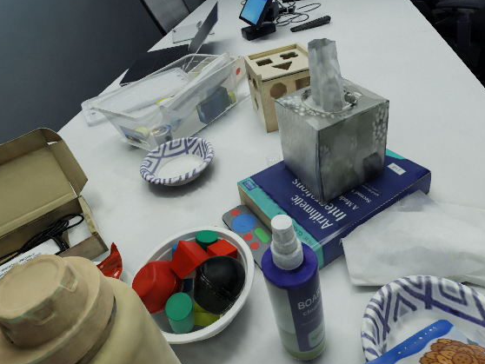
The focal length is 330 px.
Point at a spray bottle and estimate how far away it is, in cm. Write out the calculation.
Position in the image: (306, 306)
Endpoints: (271, 306), (322, 297)
Apparent size = √((322 - 271)² + (306 - 297)²) = 52 px
Actual size ≈ 5.0 cm
Distance from the camera = focal length · actual size / apparent size = 330 · 5.0 / 52 = 31.7 cm
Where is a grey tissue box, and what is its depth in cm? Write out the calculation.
Position in the image: (330, 170)
Endpoints: (282, 153), (387, 127)
Apparent size = √((387 - 282)² + (153 - 127)²) = 108 px
Actual size ≈ 16.2 cm
Distance from the camera = focal length · actual size / apparent size = 330 · 16.2 / 108 = 49.5 cm
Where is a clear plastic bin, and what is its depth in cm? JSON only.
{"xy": [140, 119], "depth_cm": 65.9}
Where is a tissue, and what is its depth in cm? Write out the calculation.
Position in the image: (320, 51)
Endpoints: (322, 38), (329, 112)
Apparent size = √((329 - 322)² + (112 - 38)²) = 74 px
Actual size ≈ 9.9 cm
Distance from the camera = focal length · actual size / apparent size = 330 · 9.9 / 74 = 44.1 cm
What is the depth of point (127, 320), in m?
0.214
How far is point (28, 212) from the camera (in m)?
0.580
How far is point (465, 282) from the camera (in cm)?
39.6
